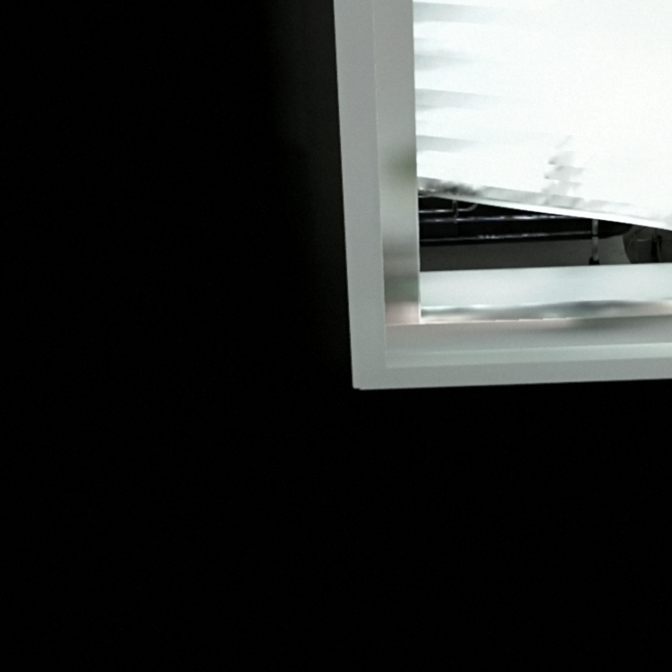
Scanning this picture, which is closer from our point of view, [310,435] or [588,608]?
[310,435]

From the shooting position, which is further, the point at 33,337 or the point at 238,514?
the point at 238,514

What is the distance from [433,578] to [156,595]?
0.984 ft

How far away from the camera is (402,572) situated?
2.968 m

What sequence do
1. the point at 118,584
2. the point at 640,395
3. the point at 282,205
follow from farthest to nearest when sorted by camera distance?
the point at 118,584 > the point at 640,395 > the point at 282,205

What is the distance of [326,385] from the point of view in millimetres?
2758

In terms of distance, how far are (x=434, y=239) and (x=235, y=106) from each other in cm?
59.0

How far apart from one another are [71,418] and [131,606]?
0.304 metres

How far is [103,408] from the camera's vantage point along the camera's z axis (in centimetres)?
277.8

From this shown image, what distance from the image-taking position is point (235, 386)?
2.757m

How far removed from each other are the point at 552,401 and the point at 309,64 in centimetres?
50.3

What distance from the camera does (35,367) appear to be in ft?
8.970

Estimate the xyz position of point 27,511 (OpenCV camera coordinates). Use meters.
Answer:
(-0.322, 0.183, 2.889)

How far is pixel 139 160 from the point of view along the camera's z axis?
100.00 inches

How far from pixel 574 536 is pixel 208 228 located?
0.586 meters

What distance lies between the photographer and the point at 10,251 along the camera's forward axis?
262.1 centimetres

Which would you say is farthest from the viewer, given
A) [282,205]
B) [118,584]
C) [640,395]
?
[118,584]

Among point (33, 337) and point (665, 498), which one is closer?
point (33, 337)

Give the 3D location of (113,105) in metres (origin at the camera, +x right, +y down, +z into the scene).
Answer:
(-0.201, -0.208, 2.492)

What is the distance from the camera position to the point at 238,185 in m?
2.564

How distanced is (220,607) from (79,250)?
551mm

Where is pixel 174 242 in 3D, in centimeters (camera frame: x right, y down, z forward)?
(-15.3, -8.9, 261.4)

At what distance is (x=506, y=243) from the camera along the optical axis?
3.125 metres
